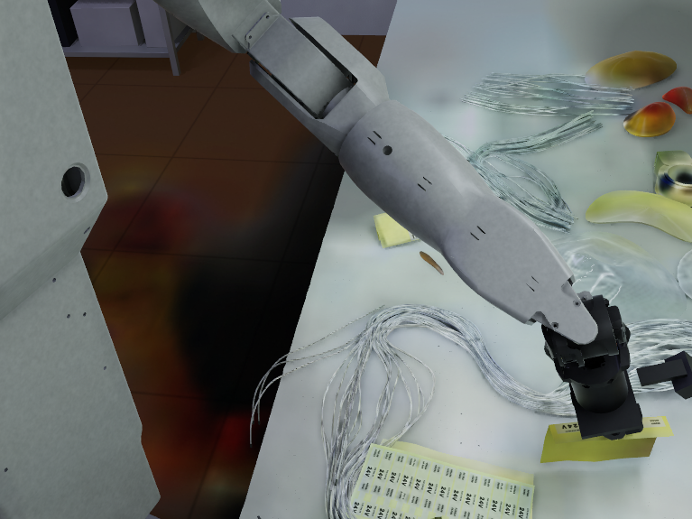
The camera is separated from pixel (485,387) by 44.9 in.
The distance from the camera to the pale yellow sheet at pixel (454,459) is 41.1 in.
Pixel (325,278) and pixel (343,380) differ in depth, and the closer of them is pixel (343,380).
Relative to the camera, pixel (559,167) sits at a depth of 62.0 in.
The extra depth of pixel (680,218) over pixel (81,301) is 25.4 in.
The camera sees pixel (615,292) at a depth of 48.3 in.
